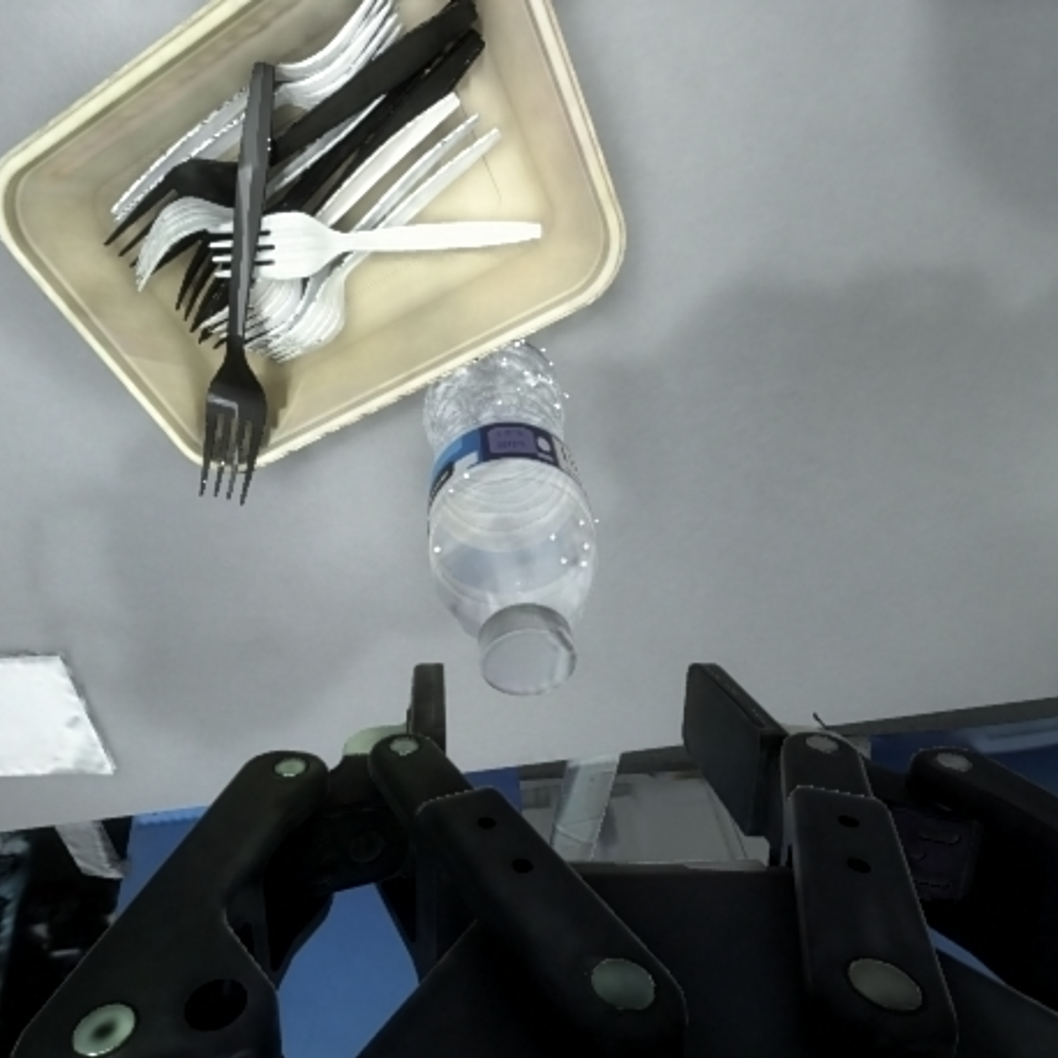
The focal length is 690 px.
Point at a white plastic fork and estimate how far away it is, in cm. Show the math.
Position in the image: (386, 202)
Edges: (354, 233), (477, 113)
Size in pixels = √((477 − 354)² + (233 − 113)²) = 172 px
Physical size ≈ 7.0 cm
Distance from the camera = focal length × physical size / size in pixels = 690 × 7.0 / 172 = 28.1 cm
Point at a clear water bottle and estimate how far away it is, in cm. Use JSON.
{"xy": [539, 530], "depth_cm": 22.1}
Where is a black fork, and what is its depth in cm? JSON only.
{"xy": [236, 382], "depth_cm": 31.9}
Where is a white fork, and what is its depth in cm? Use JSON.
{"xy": [299, 257], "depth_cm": 29.4}
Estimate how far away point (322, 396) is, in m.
0.333
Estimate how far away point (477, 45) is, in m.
0.269
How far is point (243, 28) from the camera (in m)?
0.242
